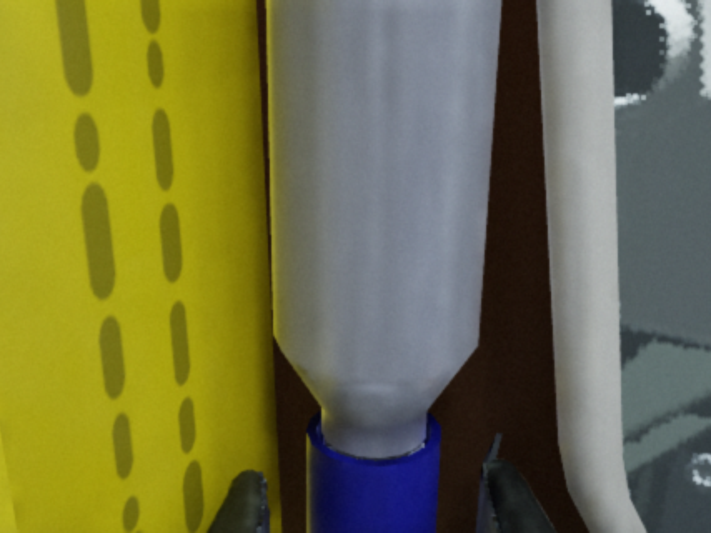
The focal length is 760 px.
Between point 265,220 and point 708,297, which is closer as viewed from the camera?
point 708,297

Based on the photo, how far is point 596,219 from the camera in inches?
3.11

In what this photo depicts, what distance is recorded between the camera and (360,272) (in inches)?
3.17

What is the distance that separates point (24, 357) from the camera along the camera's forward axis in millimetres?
65

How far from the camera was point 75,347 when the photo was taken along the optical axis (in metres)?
0.072

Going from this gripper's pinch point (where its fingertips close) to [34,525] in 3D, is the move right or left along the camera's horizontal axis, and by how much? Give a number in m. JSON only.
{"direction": "left", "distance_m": 0.031}

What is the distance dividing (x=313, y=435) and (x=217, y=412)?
13mm

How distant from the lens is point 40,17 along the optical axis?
2.52 inches

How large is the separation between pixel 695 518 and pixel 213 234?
6.6 cm

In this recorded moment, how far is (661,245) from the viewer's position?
0.078m

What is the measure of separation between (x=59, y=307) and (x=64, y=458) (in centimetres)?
1.5

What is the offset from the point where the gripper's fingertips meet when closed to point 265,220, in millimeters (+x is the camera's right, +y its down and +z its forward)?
(-16, -38, 7)

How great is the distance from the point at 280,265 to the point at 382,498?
3.2 cm

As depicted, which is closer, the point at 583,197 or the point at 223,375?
the point at 583,197

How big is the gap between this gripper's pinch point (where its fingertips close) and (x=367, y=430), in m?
0.015

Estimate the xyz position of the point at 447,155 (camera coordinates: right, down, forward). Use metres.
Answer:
(0.009, -0.011, 0.078)

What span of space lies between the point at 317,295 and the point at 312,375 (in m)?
0.011

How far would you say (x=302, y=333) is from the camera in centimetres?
8.6

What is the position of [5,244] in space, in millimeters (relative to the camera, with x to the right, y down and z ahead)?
(-29, -2, 62)

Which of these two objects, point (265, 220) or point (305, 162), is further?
point (265, 220)

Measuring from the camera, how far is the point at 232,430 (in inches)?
4.16

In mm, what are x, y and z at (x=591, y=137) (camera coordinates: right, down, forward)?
(24, -13, 77)

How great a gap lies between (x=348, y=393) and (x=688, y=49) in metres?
0.051

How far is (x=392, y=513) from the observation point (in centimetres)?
9.4
